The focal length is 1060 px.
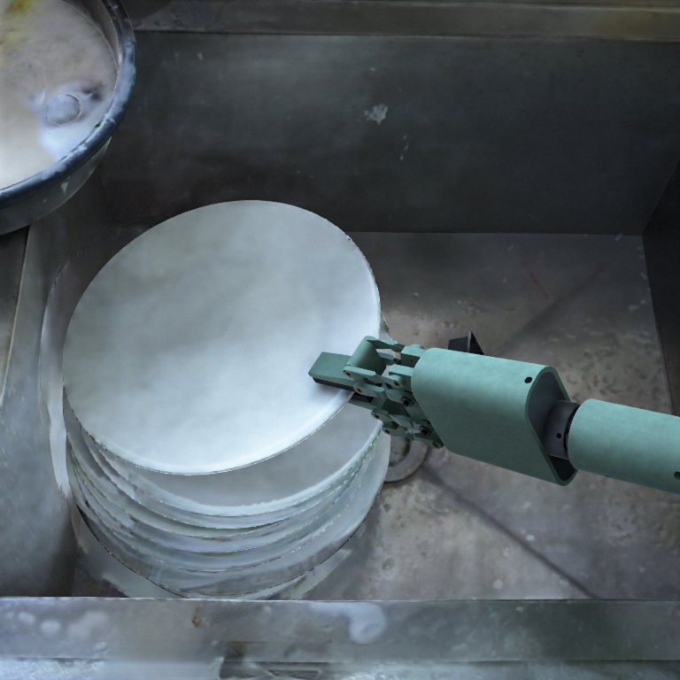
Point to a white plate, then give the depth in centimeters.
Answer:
(196, 367), 86.9 centimeters

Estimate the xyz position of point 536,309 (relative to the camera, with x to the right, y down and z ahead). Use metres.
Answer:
(0.216, -0.034, 1.171)

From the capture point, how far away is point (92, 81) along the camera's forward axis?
2.779 feet

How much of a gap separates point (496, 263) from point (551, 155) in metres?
0.154

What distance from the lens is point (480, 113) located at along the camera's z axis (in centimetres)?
102.8

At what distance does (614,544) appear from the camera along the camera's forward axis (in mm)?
1047

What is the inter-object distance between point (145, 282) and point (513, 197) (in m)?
0.433

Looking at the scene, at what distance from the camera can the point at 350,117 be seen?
1032mm

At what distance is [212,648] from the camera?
2.242 ft

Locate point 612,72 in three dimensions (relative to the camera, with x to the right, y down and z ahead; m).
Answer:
(0.250, -0.246, 0.977)

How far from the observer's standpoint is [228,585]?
883 mm

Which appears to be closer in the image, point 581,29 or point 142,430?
point 142,430

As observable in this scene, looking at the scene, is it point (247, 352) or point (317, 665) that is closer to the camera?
point (317, 665)

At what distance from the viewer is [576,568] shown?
1036 mm

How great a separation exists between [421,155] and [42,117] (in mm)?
406

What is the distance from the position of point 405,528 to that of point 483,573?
88mm

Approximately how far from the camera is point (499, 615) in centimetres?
70.0

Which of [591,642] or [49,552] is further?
[49,552]
